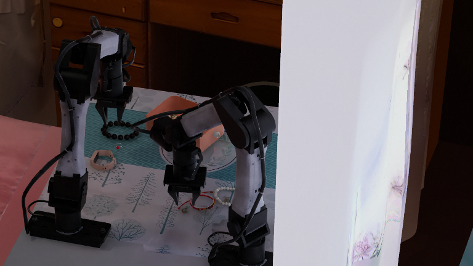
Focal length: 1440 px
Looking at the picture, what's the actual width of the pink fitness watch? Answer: 0.07 m
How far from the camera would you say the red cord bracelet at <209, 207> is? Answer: 3.60 m
